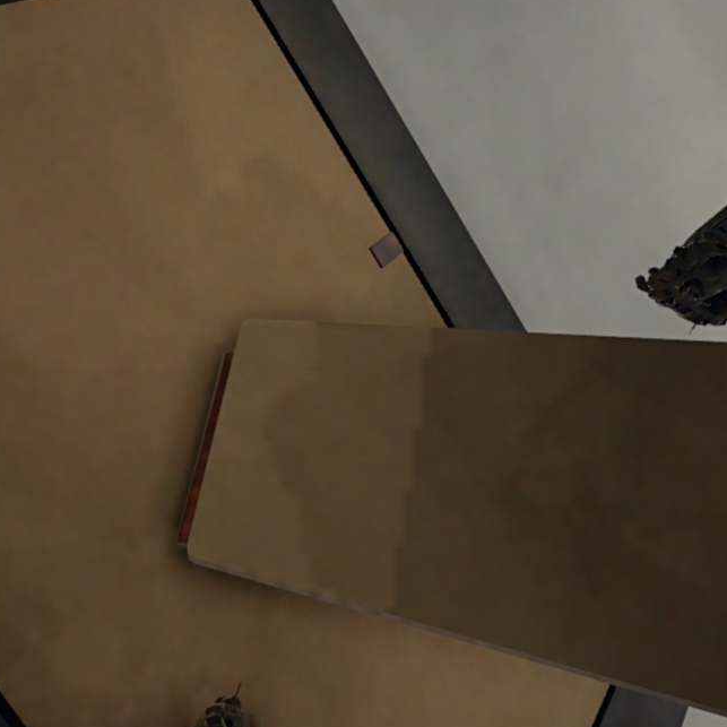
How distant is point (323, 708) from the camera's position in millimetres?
111

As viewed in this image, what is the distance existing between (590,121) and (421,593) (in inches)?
7.82

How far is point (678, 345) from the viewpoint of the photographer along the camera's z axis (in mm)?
124

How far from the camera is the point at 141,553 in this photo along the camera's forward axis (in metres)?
0.10

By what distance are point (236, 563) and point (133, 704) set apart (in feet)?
0.07

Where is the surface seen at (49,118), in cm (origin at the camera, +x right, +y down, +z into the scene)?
(-4.4, -3.4, 10.7)

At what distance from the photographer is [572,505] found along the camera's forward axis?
0.11 meters

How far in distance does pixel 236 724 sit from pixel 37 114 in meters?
0.08

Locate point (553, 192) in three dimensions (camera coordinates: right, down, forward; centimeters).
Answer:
(5.1, -4.7, 22.8)

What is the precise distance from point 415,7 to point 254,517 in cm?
15.4

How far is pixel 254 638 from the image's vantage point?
0.11m

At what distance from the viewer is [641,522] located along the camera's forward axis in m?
0.11

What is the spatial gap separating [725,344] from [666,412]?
0.65 inches

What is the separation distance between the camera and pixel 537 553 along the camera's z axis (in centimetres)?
10.5

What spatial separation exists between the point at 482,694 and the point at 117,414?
7.7 centimetres

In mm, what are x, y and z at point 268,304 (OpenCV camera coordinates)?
(-15, -9, 126)

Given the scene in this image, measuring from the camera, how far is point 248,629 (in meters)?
0.11

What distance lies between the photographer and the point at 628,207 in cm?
25.8
